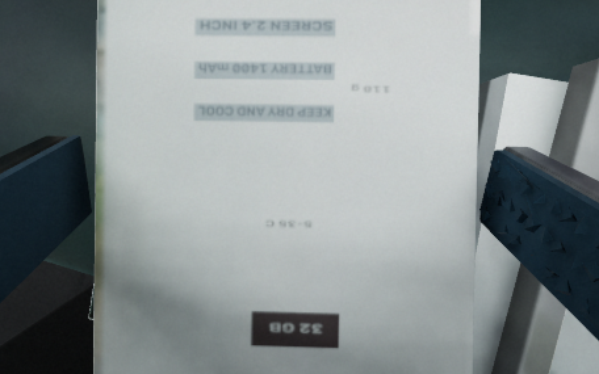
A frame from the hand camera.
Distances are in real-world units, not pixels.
The spot at pixel (x=402, y=181) and the spot at pixel (x=314, y=361) sit about 1.8 inches from each other.
The distance from the camera to the spot at pixel (x=402, y=181) is 3.6 inches.
As far as I can tell, the spot at pixel (x=389, y=142) is 3.6 inches from the camera.
The camera's distance to the spot at pixel (x=421, y=185) comes out to 3.6 inches.
The spot at pixel (x=59, y=270) is at a depth of 25.0 inches.
The spot at pixel (x=300, y=19) and the spot at pixel (x=389, y=142) sit about 1.4 inches from each other.
From the viewpoint of this photo, the spot at pixel (x=300, y=19) is 3.5 inches away.
